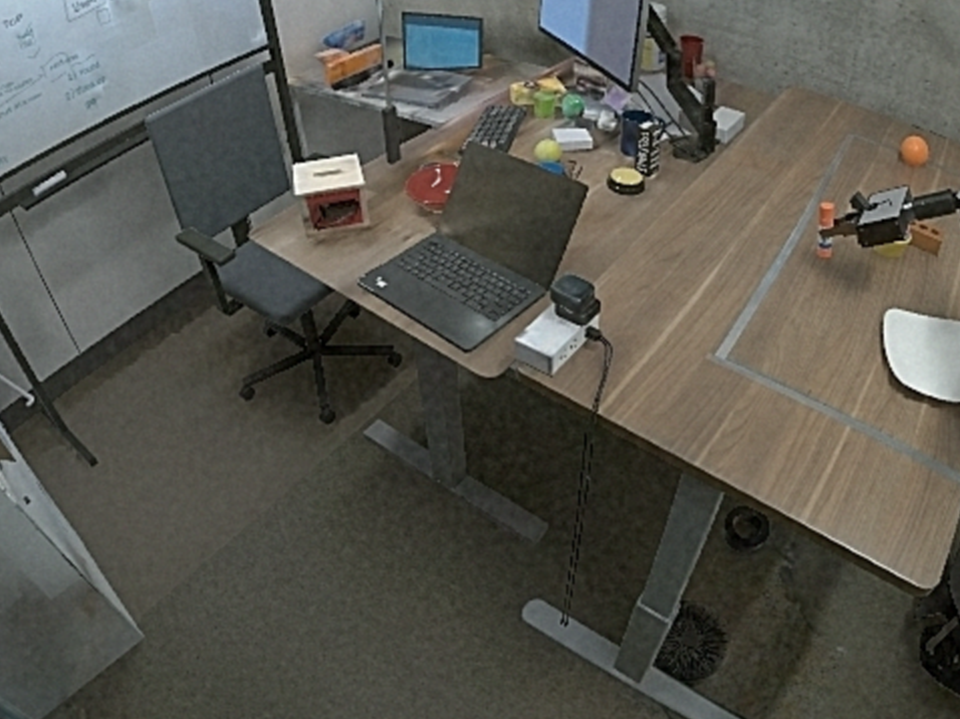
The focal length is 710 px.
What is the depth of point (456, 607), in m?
1.714
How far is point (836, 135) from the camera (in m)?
1.596
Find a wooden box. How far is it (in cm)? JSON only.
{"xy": [340, 197], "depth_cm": 148.6}
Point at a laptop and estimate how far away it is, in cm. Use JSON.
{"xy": [472, 270], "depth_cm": 138.0}
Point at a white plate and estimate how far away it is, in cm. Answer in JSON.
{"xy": [958, 364], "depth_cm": 97.3}
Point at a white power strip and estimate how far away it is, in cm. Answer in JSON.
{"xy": [547, 346], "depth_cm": 107.3}
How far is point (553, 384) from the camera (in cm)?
107.7
